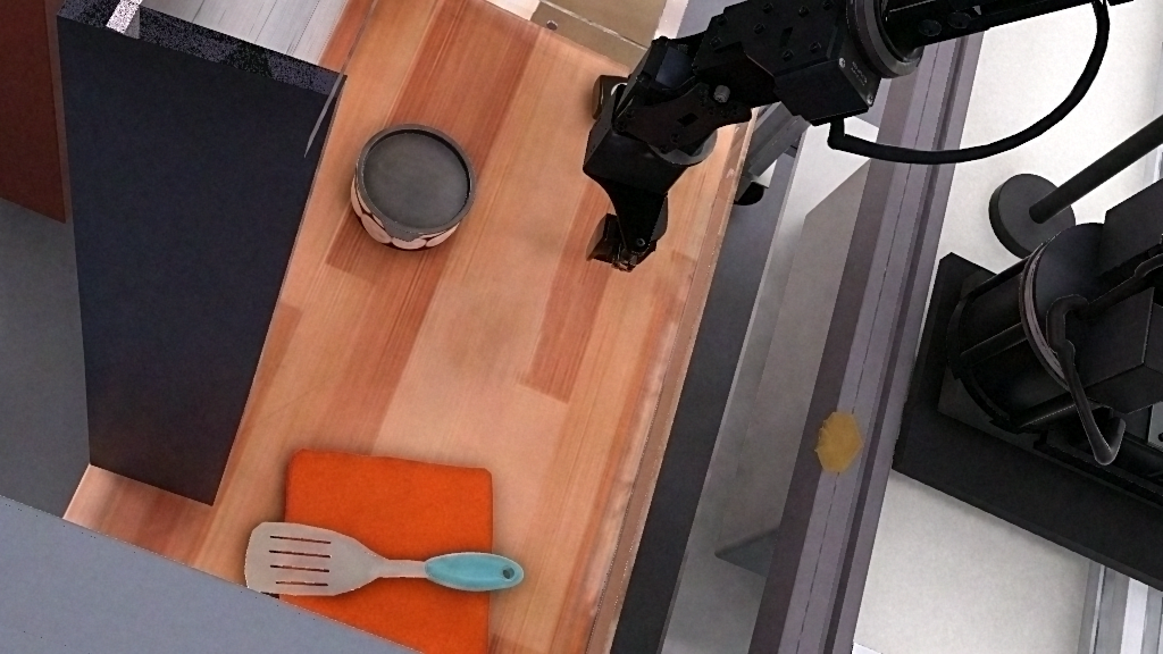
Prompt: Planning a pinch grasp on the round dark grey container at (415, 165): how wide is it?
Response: Something like 6.5 cm.

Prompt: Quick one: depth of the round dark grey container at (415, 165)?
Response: Somewhere near 72.5 cm.

